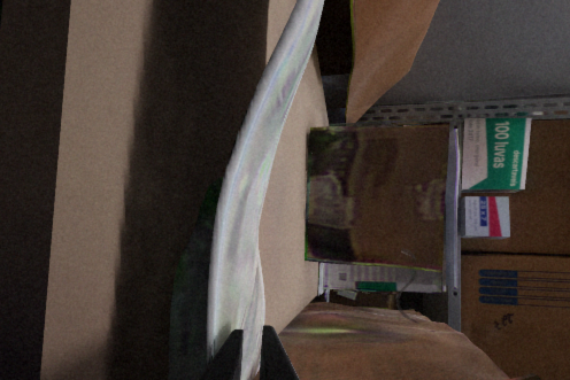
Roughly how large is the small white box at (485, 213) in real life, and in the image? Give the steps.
True size ≈ 9.9 cm
Opposite edges: (485, 196), (485, 238)
Size in the image = 238 - 196 = 42 px
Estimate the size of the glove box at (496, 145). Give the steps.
True size ≈ 17.8 cm
Opposite edges: (496, 118), (496, 192)
Size in the image = 192 - 118 = 74 px
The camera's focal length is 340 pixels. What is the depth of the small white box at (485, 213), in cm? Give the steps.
Distance = focal length · true size / size in the image = 340 · 9.9 / 42 = 80.1 cm
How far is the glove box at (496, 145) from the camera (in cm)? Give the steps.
Distance = focal length · true size / size in the image = 340 · 17.8 / 74 = 81.8 cm
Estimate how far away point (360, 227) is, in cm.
45.0
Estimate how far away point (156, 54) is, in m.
0.11
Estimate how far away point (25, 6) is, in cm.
8.1
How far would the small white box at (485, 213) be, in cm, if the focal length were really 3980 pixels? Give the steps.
Distance = focal length · true size / size in the image = 3980 · 9.9 / 42 = 938.1 cm
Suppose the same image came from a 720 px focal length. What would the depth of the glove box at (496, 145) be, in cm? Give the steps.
Distance = focal length · true size / size in the image = 720 · 17.8 / 74 = 173.2 cm
